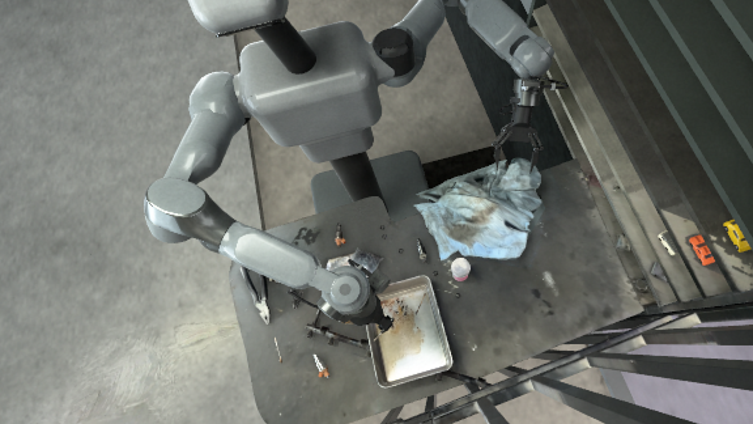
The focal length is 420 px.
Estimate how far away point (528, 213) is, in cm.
125.5
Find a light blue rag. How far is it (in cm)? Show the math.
Position in the image: (480, 204)
Edges: (433, 236), (541, 198)
Apparent size = sqrt((541 - 433)^2 + (236 - 198)^2) = 114 px
Physical size: about 33.9 cm
Distance = focal length * physical size / apparent size = 420 * 33.9 / 114 = 124.9 cm
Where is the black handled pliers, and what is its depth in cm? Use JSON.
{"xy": [260, 308], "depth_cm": 121.7}
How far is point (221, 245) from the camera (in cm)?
77.9
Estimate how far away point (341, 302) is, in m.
0.786
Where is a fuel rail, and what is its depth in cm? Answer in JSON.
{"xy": [322, 330], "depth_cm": 118.3}
